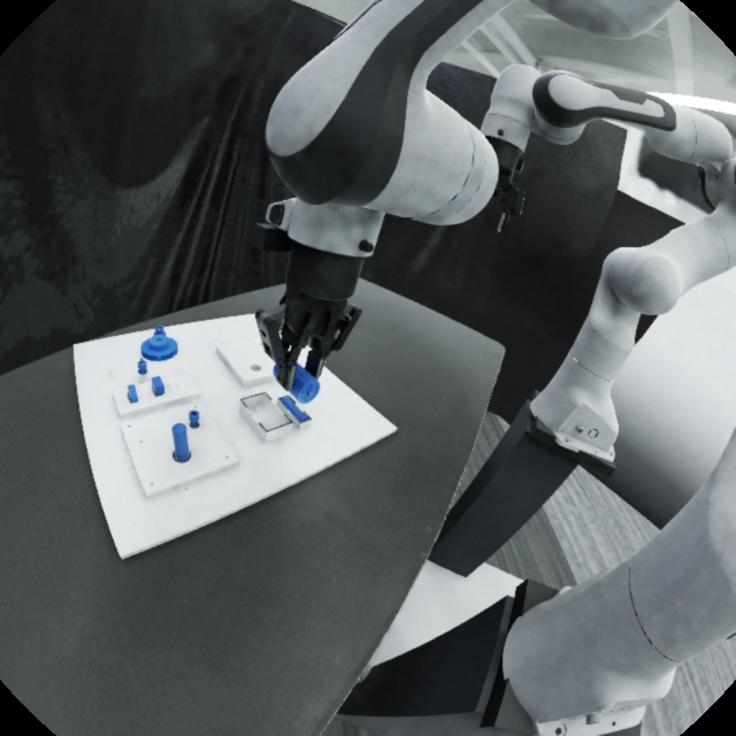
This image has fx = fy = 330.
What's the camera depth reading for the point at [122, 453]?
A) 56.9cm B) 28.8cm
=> B
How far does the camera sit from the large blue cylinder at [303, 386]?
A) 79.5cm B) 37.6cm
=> B
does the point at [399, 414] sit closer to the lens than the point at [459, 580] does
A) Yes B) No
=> A
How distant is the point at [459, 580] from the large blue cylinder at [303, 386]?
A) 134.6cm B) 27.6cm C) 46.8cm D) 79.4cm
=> D
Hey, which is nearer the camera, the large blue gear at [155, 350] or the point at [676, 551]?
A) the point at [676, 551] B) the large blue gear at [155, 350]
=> A
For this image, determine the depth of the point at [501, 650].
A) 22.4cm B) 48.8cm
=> A
